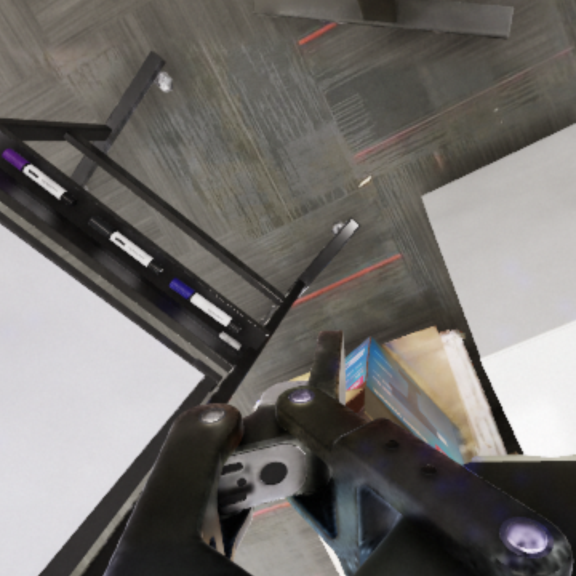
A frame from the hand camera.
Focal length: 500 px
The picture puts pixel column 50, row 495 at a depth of fifty-one centimetres.
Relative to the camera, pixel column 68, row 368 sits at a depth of sixty-five centimetres.
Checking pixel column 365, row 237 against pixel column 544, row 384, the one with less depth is pixel column 544, row 384.
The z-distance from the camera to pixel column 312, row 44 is one hundred twenty-eight centimetres.
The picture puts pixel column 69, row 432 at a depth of fifty-eight centimetres.
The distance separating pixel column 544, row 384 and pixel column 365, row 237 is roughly one hundred nine centimetres.
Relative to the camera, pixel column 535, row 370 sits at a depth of thirty-two centimetres.
